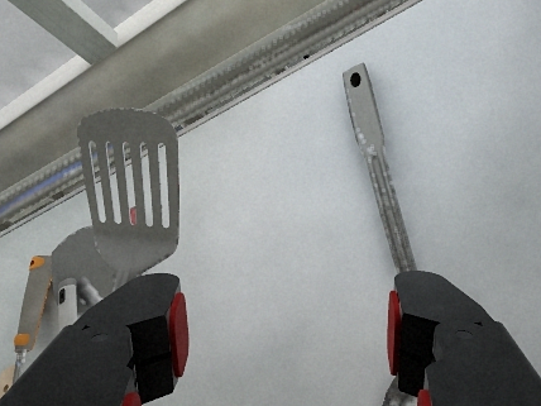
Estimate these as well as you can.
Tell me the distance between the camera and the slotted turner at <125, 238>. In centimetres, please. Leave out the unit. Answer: 31.8
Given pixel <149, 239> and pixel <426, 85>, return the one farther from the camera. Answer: pixel <426, 85>
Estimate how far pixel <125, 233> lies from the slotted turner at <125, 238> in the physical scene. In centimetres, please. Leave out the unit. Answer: 0.3
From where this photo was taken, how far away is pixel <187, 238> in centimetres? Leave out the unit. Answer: 44.3
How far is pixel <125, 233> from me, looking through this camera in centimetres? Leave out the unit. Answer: 31.8
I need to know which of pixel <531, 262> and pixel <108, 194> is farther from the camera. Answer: pixel <108, 194>
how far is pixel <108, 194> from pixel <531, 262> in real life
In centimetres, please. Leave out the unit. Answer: 27.9
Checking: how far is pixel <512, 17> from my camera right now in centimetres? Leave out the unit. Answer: 34.8
